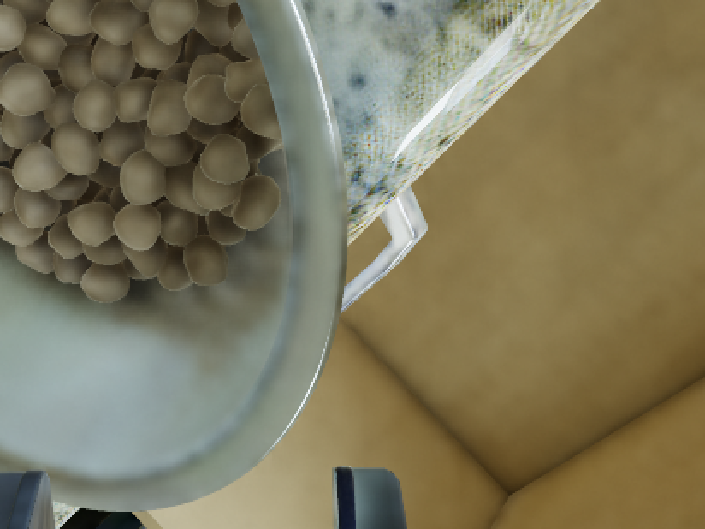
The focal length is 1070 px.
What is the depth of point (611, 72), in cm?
61.3
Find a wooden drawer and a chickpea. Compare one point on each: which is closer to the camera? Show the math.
Wooden drawer: pixel (406, 206), depth ≈ 31.8 cm
Chickpea: pixel (88, 95), depth ≈ 19.1 cm
Compare the depths: 19.1 < 31.8
Closer: chickpea
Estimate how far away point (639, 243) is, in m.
0.647
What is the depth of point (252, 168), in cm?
18.9
